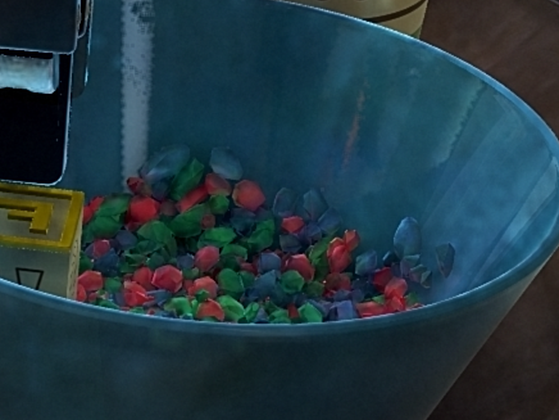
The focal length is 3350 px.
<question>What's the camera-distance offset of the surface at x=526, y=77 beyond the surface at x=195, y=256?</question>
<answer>approx. 14.5cm</answer>
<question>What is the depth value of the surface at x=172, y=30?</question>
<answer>approx. 85.4cm</answer>
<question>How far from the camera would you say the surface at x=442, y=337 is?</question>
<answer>approx. 73.1cm</answer>
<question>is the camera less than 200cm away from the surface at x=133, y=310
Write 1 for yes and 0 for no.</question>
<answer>1</answer>
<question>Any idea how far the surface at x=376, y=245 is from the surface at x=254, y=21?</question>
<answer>approx. 6.6cm</answer>
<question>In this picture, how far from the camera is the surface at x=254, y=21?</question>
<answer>approx. 85.5cm</answer>
